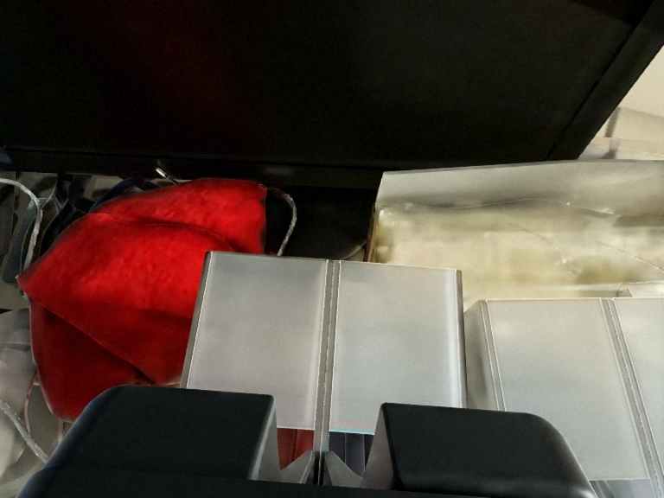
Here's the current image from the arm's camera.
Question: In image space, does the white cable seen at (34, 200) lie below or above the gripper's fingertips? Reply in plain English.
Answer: In the photo, the white cable seen at (34, 200) is above the gripper's fingertips.

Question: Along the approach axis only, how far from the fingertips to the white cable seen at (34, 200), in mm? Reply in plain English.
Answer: In the gripper's forward direction, the gap from the tips to the white cable seen at (34, 200) measures 199 mm.

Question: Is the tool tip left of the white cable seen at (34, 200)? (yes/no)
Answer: no

